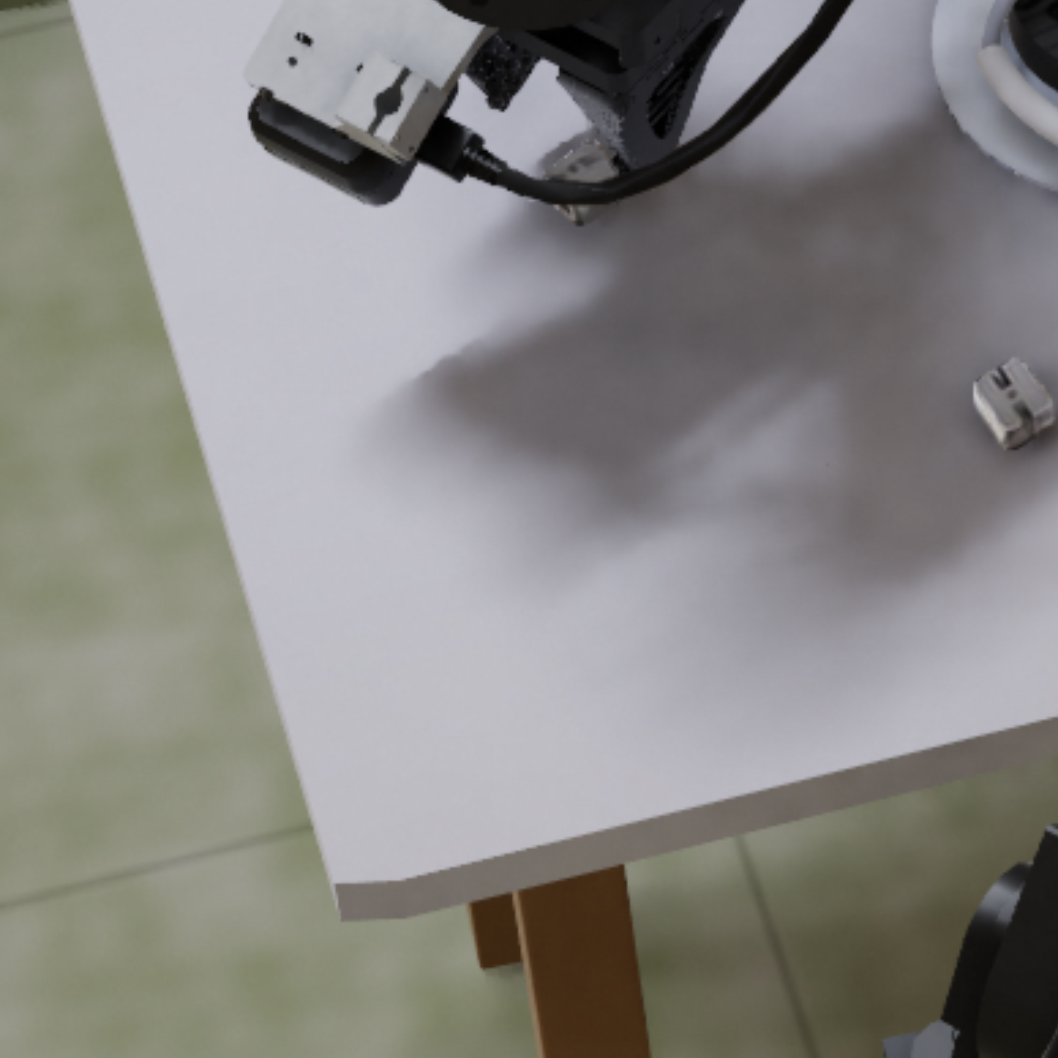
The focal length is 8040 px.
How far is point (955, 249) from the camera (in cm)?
215.6
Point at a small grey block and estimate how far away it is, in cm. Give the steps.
Position in the image: (1032, 410)
Edge pixels: (990, 371), (1036, 436)
Apparent size = sqrt((1036 - 990)**2 + (436 - 371)**2) = 80 px
Actual size ~ 2.1 cm
Depth = focal length * actual size / apparent size = 8040 * 2.1 / 80 = 211.1 cm
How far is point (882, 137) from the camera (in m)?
2.183
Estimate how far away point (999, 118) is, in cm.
217.9
